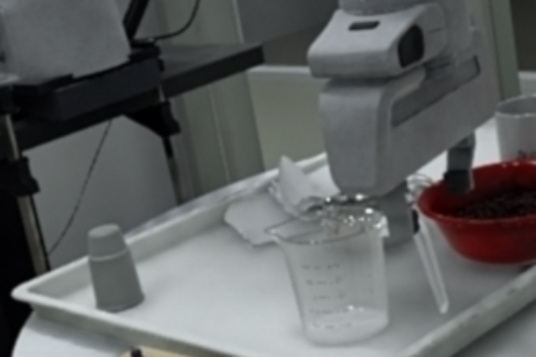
The clear measuring cup — real length?
1. 223 mm
2. 113 mm
2

50 mm of clearance, enough for the clear measuring cup?
1. Yes
2. No
2

Looking at this photo, what's the depth of the clear measuring cup?
1. 908 mm
2. 162 mm
3. 511 mm
4. 288 mm
1

